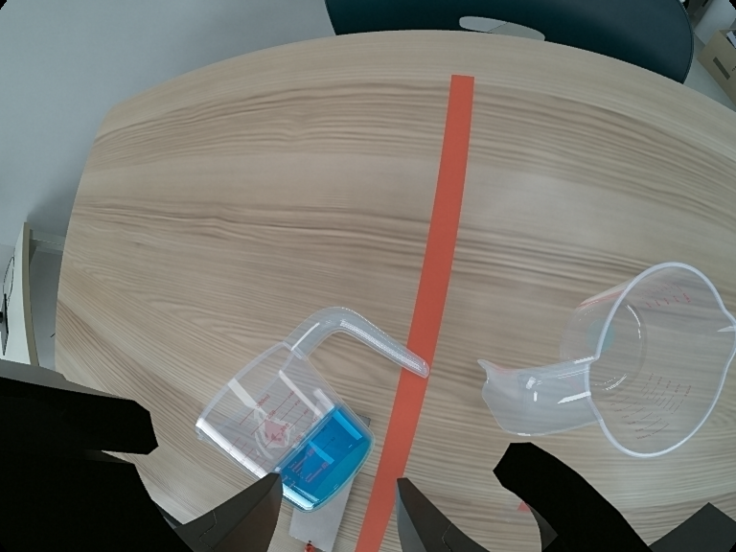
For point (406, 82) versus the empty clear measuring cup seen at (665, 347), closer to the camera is the empty clear measuring cup seen at (665, 347).
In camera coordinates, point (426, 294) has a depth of 8.3 in.
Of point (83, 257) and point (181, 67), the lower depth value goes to point (83, 257).
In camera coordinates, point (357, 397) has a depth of 8.5 in.
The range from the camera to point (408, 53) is 9.3 in.
